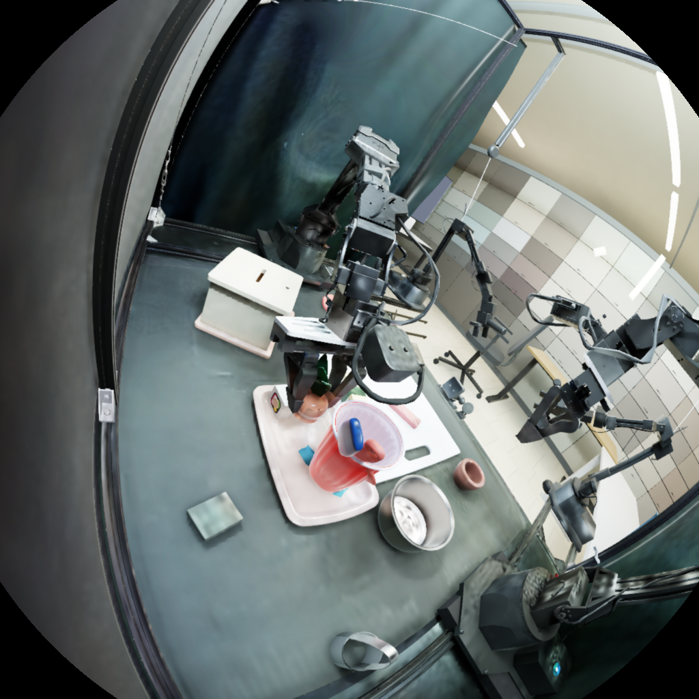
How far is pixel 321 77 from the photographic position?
52.7cm

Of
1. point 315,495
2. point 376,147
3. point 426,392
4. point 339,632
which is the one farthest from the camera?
point 426,392

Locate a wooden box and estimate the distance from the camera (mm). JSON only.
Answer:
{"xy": [235, 282], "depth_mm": 423}

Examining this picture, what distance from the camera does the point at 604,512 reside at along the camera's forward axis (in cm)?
84.8

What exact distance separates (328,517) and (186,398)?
247 millimetres

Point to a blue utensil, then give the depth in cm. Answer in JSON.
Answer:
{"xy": [350, 438], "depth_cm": 24.6}

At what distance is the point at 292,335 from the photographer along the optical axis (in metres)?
0.27

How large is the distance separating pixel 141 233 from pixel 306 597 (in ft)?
2.70

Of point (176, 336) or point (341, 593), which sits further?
point (176, 336)

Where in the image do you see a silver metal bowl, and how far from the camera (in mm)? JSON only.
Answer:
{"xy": [427, 509], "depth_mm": 401}

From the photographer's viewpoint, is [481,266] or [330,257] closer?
[481,266]

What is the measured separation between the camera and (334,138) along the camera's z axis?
74.7 centimetres

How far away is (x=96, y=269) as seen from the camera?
16.3cm

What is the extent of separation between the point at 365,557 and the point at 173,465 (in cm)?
26.8

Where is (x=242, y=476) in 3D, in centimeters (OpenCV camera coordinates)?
(-13.3, 15.9, 32.0)

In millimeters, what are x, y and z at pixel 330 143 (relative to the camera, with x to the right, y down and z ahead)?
(-63, -662, 766)

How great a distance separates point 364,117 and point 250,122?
0.34m

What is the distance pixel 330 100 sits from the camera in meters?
0.60

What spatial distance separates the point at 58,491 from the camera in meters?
0.09

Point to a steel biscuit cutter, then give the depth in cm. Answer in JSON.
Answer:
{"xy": [334, 650], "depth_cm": 18.6}

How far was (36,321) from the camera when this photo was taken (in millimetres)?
78

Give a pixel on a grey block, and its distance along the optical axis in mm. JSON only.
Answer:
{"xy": [222, 519], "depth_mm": 252}
